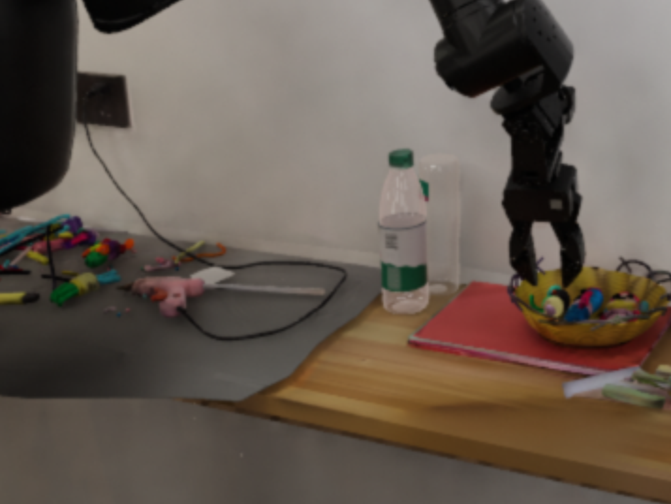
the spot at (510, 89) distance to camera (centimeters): 135
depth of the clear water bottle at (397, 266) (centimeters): 164
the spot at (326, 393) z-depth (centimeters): 146
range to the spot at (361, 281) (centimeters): 177
